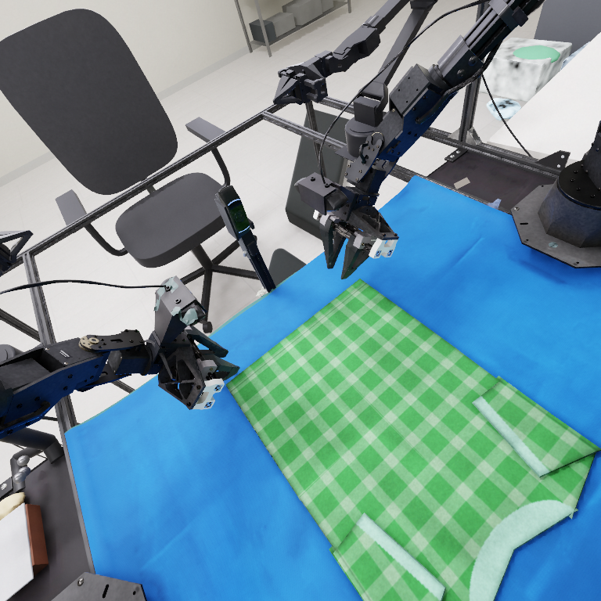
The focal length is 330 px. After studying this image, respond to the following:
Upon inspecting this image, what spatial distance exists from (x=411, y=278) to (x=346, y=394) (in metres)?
0.251

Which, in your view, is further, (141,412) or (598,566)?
(141,412)

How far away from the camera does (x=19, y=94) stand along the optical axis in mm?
1140

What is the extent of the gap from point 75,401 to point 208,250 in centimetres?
101.0

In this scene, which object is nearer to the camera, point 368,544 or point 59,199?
point 368,544

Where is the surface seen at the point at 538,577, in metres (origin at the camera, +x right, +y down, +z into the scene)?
(0.254, 0.295, 0.354)

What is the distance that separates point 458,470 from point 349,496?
0.143 m

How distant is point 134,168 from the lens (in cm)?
143.0

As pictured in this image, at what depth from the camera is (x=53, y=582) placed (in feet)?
1.507

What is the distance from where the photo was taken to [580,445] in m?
0.405

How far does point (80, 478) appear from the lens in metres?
0.516

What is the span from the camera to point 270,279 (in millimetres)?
658

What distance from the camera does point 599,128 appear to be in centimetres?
48.5

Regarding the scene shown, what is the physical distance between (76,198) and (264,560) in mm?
1316

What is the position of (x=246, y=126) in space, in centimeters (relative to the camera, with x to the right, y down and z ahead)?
(-18.3, -59.5, 113.5)

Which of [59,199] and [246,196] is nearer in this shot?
[59,199]

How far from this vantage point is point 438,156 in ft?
6.519

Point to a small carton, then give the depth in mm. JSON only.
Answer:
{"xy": [37, 541], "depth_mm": 481}
